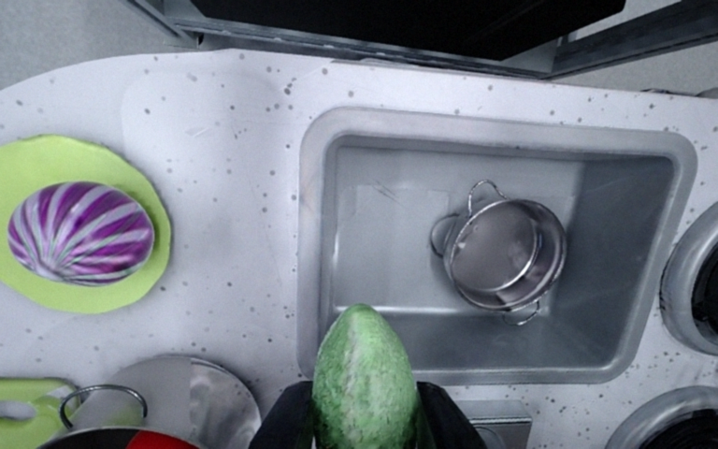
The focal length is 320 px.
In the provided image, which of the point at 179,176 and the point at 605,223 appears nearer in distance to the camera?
the point at 179,176

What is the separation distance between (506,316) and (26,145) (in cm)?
34.8

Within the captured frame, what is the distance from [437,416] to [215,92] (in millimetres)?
180

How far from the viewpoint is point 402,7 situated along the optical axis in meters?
0.34

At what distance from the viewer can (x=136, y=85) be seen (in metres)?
0.16

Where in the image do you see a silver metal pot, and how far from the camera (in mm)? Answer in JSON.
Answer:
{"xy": [513, 265], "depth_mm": 281}

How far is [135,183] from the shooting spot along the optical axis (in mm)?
165

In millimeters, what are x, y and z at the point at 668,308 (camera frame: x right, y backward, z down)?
(217, -221, 59)

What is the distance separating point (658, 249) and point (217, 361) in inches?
11.86

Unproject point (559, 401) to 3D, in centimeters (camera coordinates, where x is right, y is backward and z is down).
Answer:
(15.3, -24.1, 13.5)

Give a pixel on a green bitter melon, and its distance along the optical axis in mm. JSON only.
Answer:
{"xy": [354, 356], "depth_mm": 110}

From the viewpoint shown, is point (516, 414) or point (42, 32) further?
point (42, 32)

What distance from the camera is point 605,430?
0.830ft

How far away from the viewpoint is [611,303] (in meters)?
0.24

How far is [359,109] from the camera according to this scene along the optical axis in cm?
17.2

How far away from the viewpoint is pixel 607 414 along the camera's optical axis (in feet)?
0.82

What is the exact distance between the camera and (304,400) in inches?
4.74

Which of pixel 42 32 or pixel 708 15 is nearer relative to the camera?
pixel 708 15

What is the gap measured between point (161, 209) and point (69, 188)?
0.125ft
